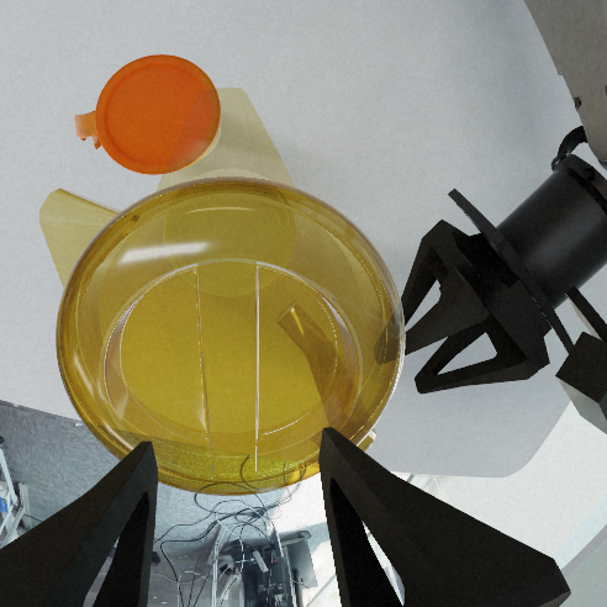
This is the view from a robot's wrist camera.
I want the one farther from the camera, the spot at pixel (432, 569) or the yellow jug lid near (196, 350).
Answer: yellow jug lid near (196, 350)
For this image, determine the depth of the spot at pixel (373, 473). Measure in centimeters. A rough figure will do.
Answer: 8
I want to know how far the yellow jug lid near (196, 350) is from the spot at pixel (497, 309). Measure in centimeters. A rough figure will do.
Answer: 14
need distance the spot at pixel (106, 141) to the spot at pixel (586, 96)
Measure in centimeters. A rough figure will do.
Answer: 26
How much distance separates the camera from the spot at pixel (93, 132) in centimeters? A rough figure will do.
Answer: 18
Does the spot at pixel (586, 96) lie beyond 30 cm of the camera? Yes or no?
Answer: No
